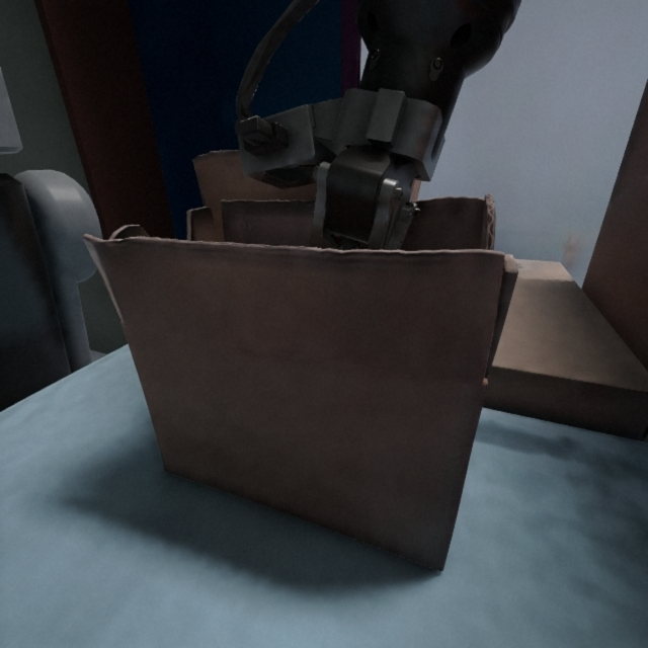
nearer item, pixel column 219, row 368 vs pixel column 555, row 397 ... Pixel column 219, row 368.
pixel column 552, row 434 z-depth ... 304 mm.
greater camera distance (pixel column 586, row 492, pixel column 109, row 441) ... Pixel column 109, row 441.
